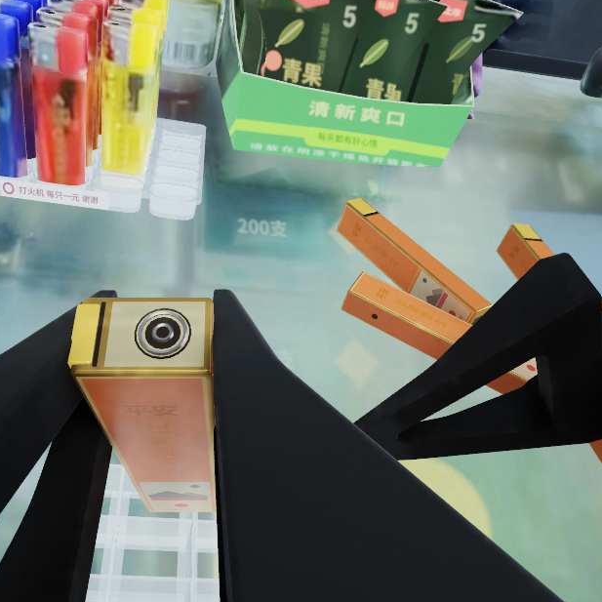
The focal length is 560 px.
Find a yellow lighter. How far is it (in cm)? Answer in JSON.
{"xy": [127, 111], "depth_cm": 25.2}
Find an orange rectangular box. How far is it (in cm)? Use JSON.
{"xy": [150, 373], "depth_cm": 6.9}
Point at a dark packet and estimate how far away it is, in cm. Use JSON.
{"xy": [319, 21], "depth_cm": 29.0}
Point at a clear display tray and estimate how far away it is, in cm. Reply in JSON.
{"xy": [178, 158], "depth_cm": 29.8}
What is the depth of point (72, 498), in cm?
7.9
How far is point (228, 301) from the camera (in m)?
0.09
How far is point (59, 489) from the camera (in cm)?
8.0
